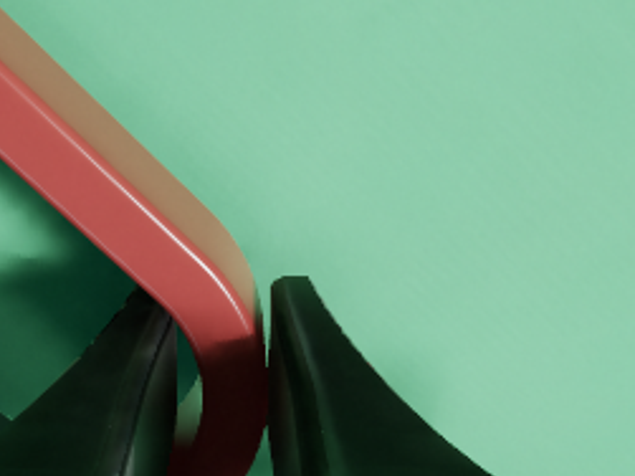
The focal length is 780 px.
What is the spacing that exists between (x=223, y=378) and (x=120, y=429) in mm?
28

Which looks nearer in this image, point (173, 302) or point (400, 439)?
point (400, 439)

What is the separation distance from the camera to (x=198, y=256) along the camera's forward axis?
0.319 feet

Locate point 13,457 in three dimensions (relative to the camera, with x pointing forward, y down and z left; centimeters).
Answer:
(7.0, 2.0, 2.8)

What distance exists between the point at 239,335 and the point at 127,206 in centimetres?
2.2

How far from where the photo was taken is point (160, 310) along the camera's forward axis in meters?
0.103

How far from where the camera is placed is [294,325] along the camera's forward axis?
3.94 inches

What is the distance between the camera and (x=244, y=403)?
105mm

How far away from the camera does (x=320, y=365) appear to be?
0.298 feet

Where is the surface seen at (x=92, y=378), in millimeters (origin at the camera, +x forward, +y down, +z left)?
(85, 16, 25)

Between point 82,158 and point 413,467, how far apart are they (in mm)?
51

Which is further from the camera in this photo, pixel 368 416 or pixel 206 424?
pixel 206 424

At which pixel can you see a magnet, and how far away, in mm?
[21, 84], 88 mm

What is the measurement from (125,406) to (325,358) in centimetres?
2.5

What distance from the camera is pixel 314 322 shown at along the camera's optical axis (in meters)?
0.101

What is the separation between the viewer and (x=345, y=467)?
71mm

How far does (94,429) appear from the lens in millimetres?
76
